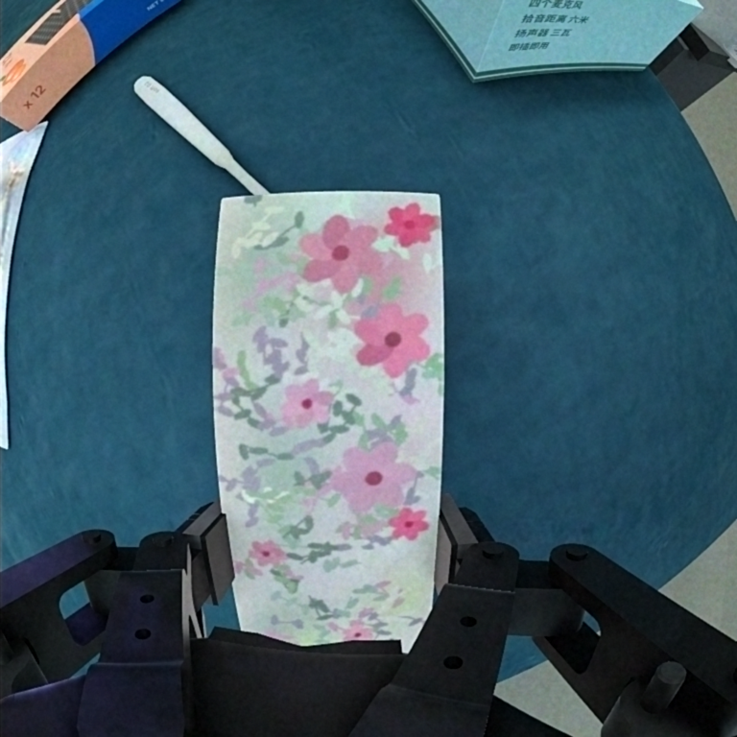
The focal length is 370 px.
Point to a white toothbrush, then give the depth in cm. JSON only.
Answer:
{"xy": [160, 97], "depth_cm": 16.7}

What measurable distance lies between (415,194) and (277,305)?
1.83 inches

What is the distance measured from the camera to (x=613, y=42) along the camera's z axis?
0.136 metres

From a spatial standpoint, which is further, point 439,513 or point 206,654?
point 439,513

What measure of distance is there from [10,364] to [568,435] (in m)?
0.372

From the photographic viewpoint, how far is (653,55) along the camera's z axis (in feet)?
0.479

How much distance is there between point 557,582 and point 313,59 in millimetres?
271

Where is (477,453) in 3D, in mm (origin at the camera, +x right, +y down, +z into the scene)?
(56, 43, 182)

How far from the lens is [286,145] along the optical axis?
17.7 cm

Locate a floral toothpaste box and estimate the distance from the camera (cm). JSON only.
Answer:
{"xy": [364, 541], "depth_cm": 9.5}

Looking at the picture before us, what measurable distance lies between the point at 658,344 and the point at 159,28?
0.425 meters

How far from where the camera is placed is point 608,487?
183mm

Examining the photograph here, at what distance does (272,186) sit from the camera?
17.8cm

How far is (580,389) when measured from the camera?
7.12 inches

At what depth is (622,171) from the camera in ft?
0.576

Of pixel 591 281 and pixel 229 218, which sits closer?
pixel 229 218

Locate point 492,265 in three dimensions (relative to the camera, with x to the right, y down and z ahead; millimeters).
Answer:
(64, -53, 179)

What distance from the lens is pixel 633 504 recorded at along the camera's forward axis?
7.21 inches

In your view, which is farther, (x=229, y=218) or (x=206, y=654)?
(x=229, y=218)
